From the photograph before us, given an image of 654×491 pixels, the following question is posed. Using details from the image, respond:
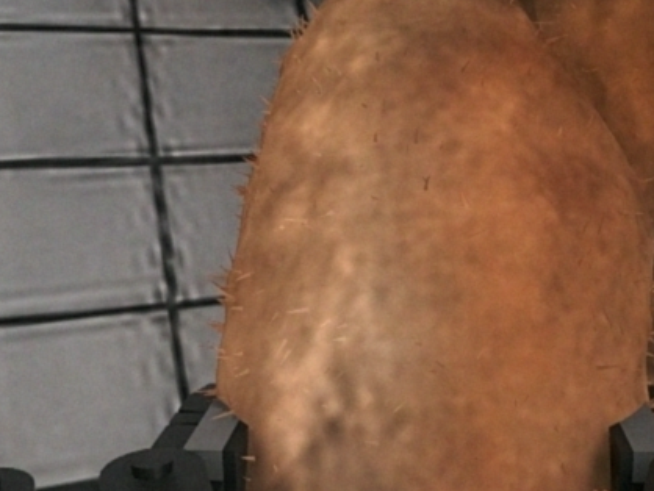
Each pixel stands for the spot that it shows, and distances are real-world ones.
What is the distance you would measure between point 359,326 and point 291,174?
27 millimetres

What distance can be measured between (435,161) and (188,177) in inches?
5.08

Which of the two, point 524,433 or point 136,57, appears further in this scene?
point 136,57

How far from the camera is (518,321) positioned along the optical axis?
0.121 meters

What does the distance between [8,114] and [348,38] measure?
0.127 metres

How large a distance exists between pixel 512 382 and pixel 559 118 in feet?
0.131

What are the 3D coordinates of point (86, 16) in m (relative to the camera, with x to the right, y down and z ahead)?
(-0.062, -0.060, 0.257)

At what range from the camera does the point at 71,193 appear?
9.33 inches

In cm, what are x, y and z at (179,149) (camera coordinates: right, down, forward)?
(-3.7, -2.4, 25.0)

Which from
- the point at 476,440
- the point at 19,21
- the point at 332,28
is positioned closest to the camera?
the point at 476,440

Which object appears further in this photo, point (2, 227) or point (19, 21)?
point (19, 21)

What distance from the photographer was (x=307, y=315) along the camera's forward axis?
12.5 centimetres

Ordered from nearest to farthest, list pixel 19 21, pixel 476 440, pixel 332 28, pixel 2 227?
pixel 476 440 < pixel 332 28 < pixel 2 227 < pixel 19 21

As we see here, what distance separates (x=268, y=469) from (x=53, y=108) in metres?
0.147

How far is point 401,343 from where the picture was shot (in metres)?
0.119

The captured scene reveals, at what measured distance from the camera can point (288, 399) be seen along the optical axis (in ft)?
0.407

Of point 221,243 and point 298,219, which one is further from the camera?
point 221,243

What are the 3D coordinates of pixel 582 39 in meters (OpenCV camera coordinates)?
(0.037, -0.030, 0.140)

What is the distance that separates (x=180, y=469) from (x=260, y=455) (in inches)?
0.56

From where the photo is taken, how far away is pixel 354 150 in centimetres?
13.1

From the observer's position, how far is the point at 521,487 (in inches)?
4.67

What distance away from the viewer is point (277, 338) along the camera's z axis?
12.7 centimetres

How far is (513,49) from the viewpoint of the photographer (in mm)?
139
